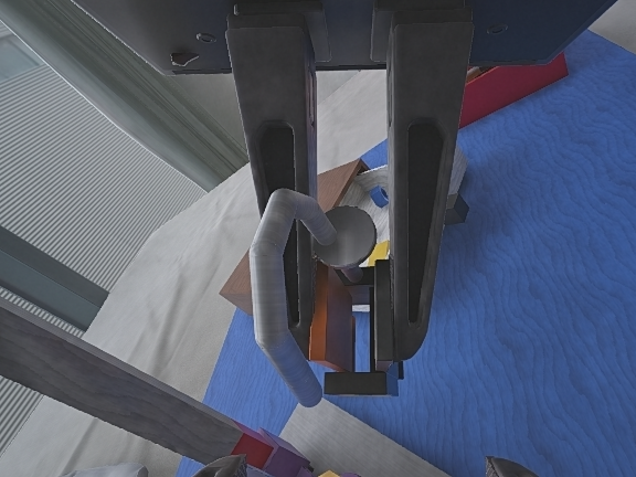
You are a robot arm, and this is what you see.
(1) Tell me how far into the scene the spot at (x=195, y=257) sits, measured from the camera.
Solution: 942 mm from the camera.
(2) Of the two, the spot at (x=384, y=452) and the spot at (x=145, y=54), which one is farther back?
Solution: Farther: the spot at (x=384, y=452)
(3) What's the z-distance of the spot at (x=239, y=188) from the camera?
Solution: I'd say 1170 mm.
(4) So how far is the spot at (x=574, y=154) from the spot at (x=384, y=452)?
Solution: 259 mm or so.
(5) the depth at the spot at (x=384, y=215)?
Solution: Depth: 398 mm.
